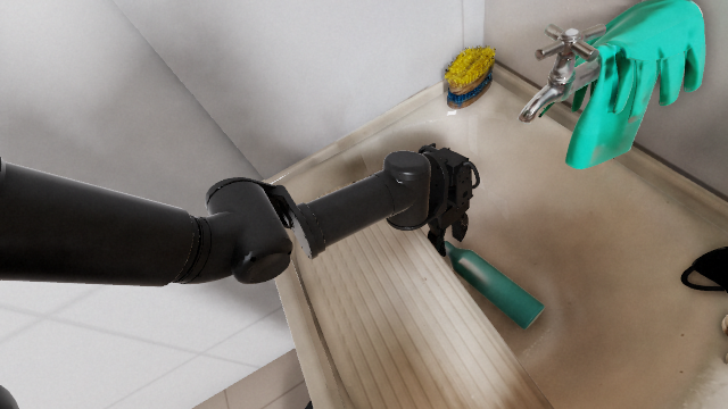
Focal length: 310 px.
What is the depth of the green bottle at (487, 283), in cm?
65.2
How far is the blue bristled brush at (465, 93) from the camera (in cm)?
67.9
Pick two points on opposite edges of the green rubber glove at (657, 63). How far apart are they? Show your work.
True size ≈ 12.4 cm
Opposite edges: (629, 8), (675, 99)
Size in pixels = √((675 − 629)² + (99 − 8)²) = 102 px
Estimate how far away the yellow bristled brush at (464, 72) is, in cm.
64.7
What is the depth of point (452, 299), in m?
0.527
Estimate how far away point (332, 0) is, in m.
0.494
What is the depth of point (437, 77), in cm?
69.0
